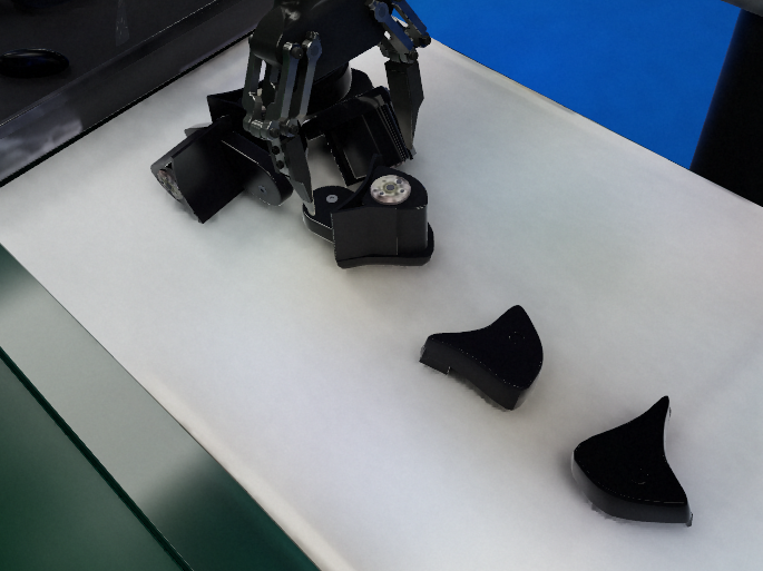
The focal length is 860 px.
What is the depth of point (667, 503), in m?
0.443
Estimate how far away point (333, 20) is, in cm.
48.0
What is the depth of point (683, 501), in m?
0.442
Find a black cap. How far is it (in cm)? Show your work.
Pixel: (636, 451)
Edge pixels: (576, 481), (668, 463)
Size in the image = √((668 − 576)² + (481 − 463)²) = 94 px
Physical size ≈ 5.0 cm
Distance = focal length × physical size ÷ size in the image = 860 × 5.0 ÷ 94 = 45.7 cm
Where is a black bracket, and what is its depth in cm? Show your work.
Pixel: (236, 165)
Edge pixels: (191, 210), (255, 144)
Size in the image = √((255 − 191)² + (210 − 144)²) = 92 px
Physical size ≈ 6.8 cm
Distance = focal length × physical size ÷ size in the image = 860 × 6.8 ÷ 92 = 63.6 cm
